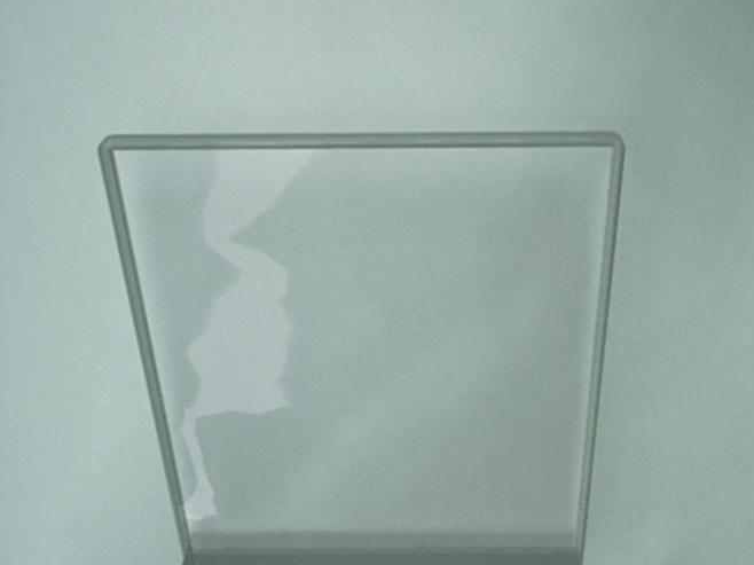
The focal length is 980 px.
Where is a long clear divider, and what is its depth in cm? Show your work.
Position in the image: (411, 395)
Opposite edges: (164, 467), (592, 467)
Span in the image = 592 - 164 = 428 px
Actual span ≈ 4.9 cm
Distance from the camera = focal length * actual span / span in the image = 980 * 4.9 / 428 = 11.2 cm
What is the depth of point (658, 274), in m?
0.10
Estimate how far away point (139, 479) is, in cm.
11.9
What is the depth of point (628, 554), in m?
0.12
